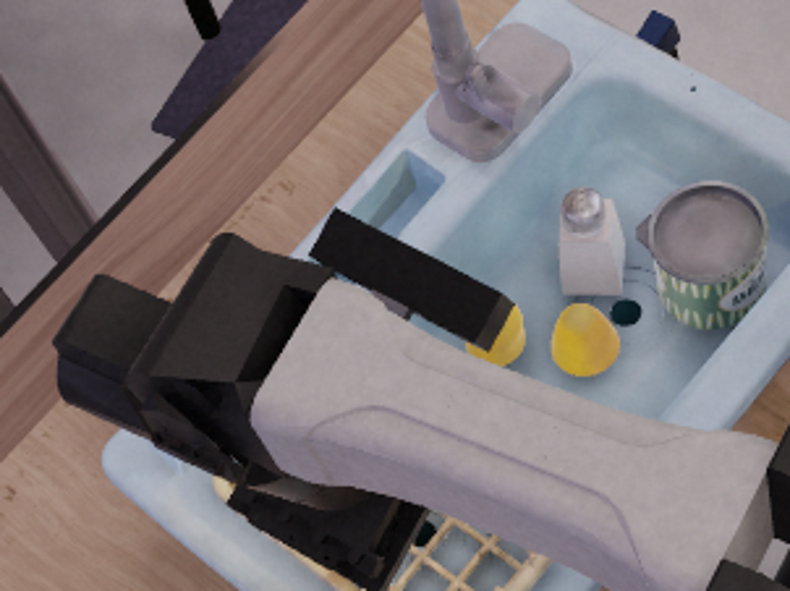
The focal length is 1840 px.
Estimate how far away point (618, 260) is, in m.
1.052
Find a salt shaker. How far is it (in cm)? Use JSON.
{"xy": [589, 228], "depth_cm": 101.5}
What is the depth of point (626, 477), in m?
0.614
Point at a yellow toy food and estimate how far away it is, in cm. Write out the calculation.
Pixel: (574, 346)
Opposite edges: (551, 339), (619, 339)
Size in the image = 619 − 551 = 68 px
Real size ≈ 3.9 cm
Distance = focal length × real size / size in the image = 1840 × 3.9 / 68 = 105.5 cm
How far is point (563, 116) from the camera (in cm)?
107.5
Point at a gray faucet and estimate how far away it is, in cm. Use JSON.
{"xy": [503, 100], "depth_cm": 101.4}
